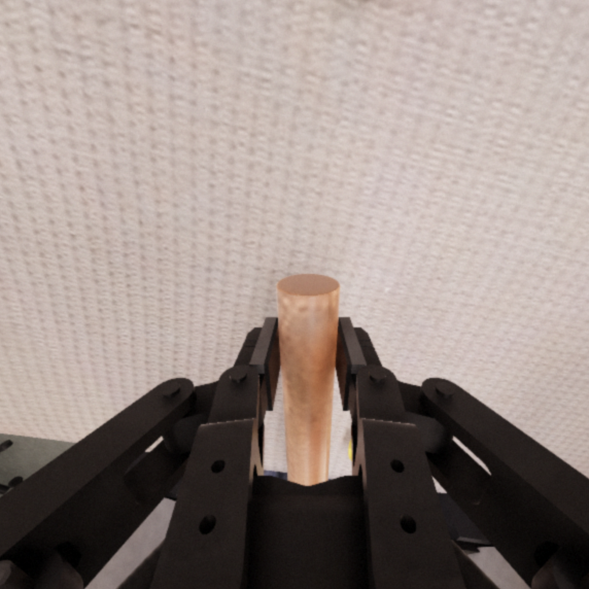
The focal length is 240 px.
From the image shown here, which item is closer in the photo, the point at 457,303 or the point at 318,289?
the point at 318,289

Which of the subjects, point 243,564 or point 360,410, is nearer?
point 243,564

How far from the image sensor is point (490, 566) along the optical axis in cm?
28.7

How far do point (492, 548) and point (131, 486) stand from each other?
1.716 ft

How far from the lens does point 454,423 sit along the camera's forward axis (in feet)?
0.183

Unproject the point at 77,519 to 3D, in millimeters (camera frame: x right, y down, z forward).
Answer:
(-42, 46, 47)

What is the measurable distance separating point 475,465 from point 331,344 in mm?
58

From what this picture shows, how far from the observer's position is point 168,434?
68 mm

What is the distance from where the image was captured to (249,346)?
98mm

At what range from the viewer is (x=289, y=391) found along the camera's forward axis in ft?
0.354

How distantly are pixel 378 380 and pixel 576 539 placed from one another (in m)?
0.044

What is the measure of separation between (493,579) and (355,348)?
0.490 metres

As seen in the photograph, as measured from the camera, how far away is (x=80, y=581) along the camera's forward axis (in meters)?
0.044

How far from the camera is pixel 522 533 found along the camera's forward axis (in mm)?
43

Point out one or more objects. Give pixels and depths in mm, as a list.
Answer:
- brown wooden stick (310, 314): 90 mm

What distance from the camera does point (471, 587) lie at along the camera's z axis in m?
0.031

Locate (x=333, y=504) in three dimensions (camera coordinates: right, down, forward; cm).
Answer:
(0.8, 4.1, 4.2)

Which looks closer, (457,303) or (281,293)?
(281,293)
